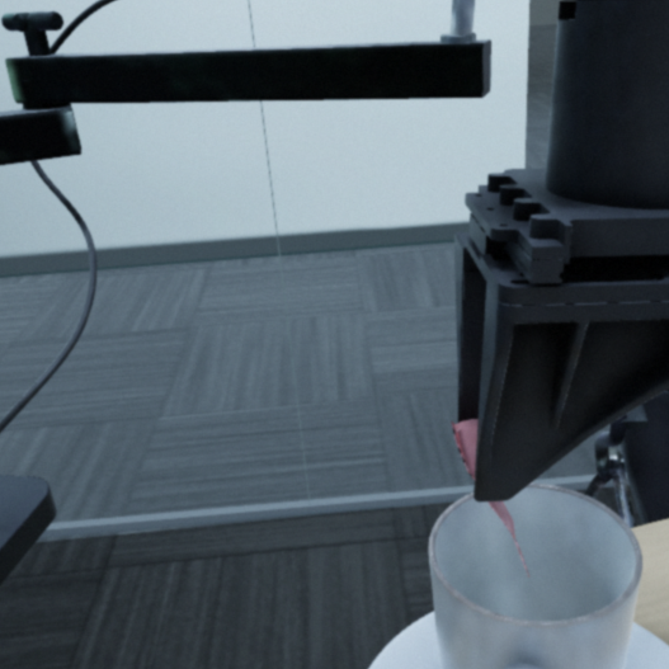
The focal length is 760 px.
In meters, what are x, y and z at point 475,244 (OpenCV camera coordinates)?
(0.047, -0.029, 0.247)

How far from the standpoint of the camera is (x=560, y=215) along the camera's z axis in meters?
0.203

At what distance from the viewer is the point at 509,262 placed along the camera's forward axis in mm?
228

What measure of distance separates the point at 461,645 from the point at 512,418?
12.2 centimetres

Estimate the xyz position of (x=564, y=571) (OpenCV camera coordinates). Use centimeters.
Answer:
(11.4, 11.7, 36.3)

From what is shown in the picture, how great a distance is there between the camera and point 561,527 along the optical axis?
1.165 ft

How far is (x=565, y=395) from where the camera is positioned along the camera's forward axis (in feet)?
0.744

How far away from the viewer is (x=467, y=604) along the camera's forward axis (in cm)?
29.1

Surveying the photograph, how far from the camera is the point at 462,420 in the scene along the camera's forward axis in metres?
0.281

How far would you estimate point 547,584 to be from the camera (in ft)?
1.219

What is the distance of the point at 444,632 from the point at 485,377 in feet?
0.476

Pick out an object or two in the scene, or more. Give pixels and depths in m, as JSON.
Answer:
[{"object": "white mug", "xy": [555, 626], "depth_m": 0.276}]

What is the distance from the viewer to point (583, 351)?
22.7cm
